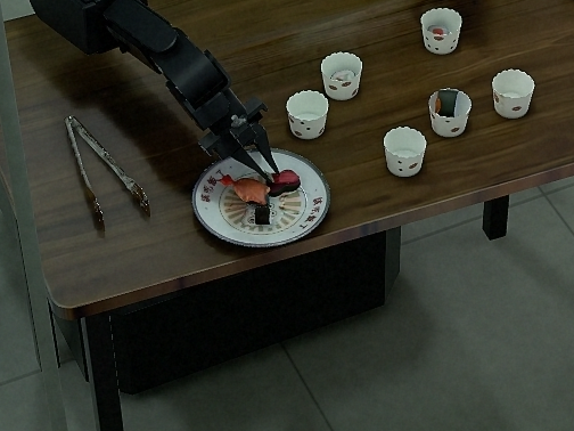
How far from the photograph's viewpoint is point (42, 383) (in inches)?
143.44

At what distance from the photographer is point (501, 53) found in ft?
10.213

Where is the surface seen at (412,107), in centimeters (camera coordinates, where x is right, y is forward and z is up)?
(18.4, 303.5, 15.7)

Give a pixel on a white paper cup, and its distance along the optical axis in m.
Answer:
[515, 98], 2.979 m

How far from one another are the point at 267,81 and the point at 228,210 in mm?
277

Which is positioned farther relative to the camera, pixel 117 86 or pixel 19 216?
pixel 117 86

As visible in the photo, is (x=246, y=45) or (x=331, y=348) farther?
(x=331, y=348)

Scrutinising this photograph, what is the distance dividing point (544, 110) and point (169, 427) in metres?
0.948

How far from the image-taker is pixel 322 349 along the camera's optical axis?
3684mm

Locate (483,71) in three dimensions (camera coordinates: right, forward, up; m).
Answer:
(0.292, 3.086, 0.214)

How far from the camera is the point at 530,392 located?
3.608 metres

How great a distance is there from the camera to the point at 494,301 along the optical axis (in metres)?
3.753

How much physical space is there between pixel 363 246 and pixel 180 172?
69.6 cm

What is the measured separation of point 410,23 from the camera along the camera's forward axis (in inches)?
124.50

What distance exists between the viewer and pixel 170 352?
3.549m

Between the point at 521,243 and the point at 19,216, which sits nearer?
the point at 19,216

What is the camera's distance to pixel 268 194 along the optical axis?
2.905 metres

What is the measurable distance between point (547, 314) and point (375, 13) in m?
0.806
